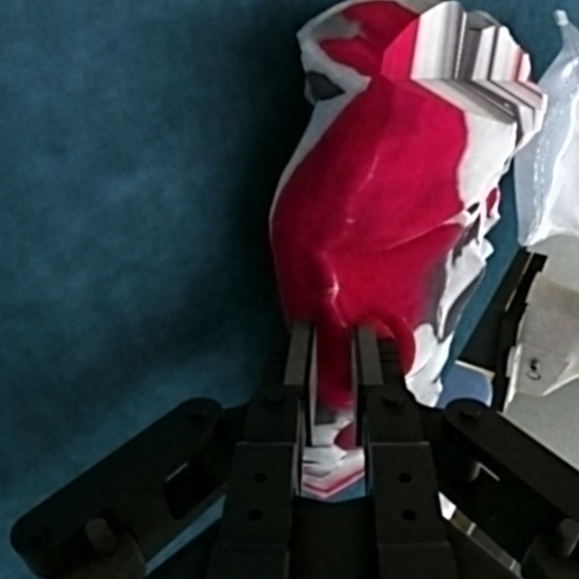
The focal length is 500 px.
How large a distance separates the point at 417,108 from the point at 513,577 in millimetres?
104

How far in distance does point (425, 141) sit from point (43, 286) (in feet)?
0.343

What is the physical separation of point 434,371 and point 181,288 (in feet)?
0.391

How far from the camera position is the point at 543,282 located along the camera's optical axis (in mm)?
650

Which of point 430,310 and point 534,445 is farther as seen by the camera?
point 430,310

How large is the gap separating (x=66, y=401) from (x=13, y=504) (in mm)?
36

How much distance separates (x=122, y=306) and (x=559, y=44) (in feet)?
2.277

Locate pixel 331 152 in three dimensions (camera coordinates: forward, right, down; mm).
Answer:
(127, 11, -36)

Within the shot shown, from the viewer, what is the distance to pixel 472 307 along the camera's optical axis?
45.9 cm

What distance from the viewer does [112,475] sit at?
9.6 cm

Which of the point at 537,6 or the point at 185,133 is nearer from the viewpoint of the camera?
the point at 185,133

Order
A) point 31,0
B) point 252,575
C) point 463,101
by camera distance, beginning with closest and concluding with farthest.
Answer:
point 252,575 → point 31,0 → point 463,101

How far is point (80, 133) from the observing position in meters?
0.114

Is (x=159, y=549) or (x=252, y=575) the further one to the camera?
(x=159, y=549)

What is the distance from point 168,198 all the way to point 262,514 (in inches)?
3.75

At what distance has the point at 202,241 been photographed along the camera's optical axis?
15.9 centimetres

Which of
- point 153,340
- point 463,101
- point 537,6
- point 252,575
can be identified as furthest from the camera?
point 537,6

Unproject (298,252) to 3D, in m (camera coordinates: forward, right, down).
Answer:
(0.149, 0.003, -0.011)

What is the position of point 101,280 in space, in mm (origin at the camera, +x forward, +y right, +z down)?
(131, -52, -2)

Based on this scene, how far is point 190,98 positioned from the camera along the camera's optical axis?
5.42 inches

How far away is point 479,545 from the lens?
0.078 metres

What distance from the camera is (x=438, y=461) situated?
0.111 m

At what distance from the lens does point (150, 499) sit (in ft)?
0.323
